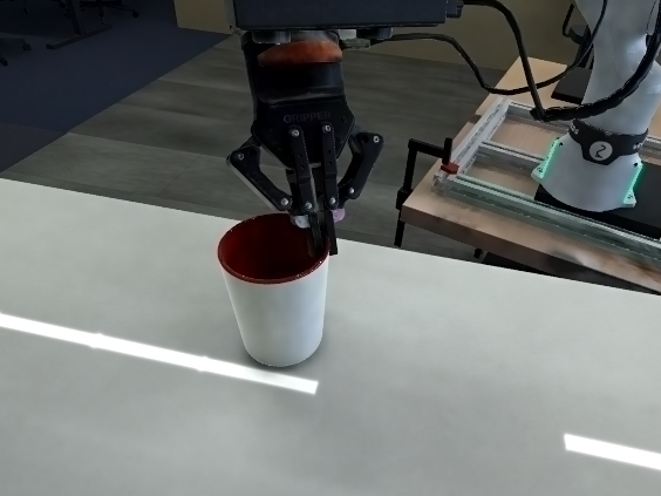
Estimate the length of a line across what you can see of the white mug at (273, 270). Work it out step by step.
Actual span ≈ 13.3 cm
Opposite edges: (273, 213), (273, 365)
Span in the image = 365 − 213 = 152 px
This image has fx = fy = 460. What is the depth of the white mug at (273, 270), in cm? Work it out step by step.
Depth = focal length × actual span / span in the image = 460 × 13.3 / 152 = 40.2 cm
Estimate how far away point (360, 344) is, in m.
0.437
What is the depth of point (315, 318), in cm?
38.7
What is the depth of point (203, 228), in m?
0.561
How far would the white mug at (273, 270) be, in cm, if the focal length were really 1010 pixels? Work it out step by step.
Depth = focal length × actual span / span in the image = 1010 × 13.3 / 152 = 88.4 cm
